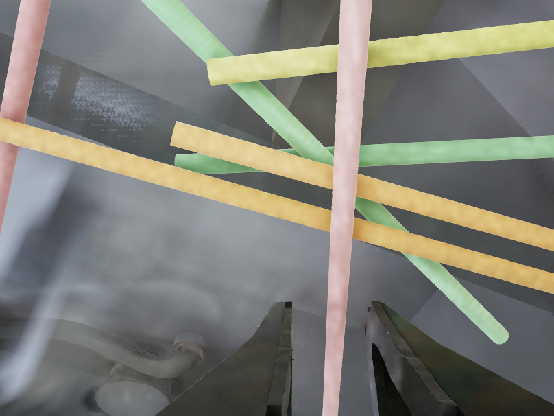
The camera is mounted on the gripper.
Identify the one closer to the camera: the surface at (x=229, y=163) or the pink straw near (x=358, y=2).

pink straw near (x=358, y=2)

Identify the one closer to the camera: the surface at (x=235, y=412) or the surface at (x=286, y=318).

surface at (x=235, y=412)

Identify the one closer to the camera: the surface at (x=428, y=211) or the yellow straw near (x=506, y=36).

yellow straw near (x=506, y=36)

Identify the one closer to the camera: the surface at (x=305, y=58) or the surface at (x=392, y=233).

surface at (x=305, y=58)

